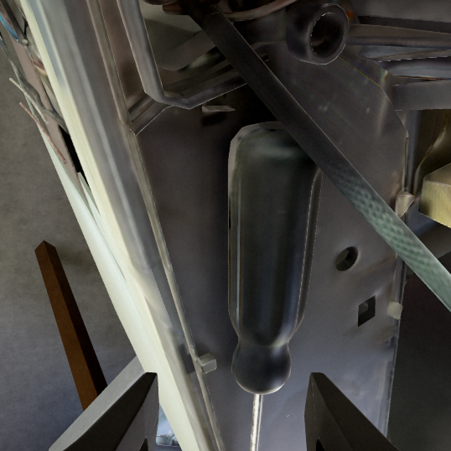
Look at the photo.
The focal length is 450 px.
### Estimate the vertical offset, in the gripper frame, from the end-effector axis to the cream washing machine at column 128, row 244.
18 mm up

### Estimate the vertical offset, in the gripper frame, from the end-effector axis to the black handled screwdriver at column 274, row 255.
22 mm up

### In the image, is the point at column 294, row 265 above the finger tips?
yes

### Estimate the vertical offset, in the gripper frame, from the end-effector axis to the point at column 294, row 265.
18 mm up

